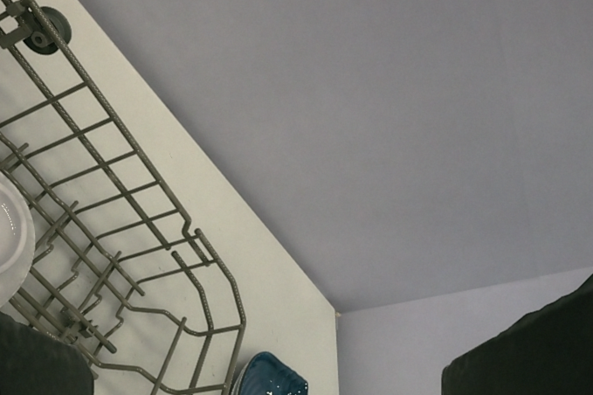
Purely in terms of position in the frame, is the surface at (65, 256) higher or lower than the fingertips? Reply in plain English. In the frame, the surface at (65, 256) appears higher than the fingertips.
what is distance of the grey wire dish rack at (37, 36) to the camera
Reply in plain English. I'd say 29.8 centimetres.
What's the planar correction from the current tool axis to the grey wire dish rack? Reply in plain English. Jog 15.8 centimetres left and 10.2 centimetres up.
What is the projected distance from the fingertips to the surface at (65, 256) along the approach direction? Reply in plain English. 25.9 centimetres forward.
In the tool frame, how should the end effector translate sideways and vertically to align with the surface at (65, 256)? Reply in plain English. Go 17.8 centimetres left and 6.3 centimetres down.
